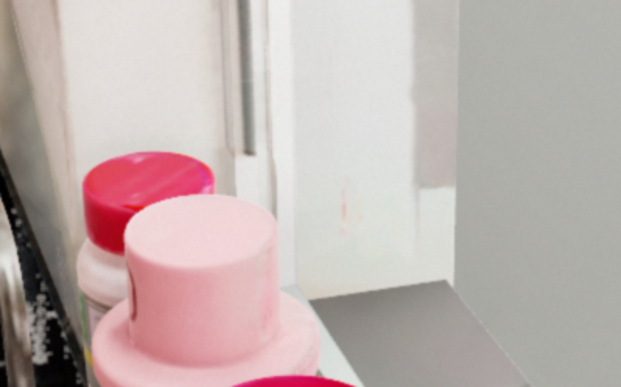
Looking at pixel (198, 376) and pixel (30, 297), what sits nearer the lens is pixel (198, 376).
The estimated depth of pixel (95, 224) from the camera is 28.5 inches.
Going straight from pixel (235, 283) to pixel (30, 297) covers 13.4 inches.
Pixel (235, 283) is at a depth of 25.5 inches.
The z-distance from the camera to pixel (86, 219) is 28.8 inches.
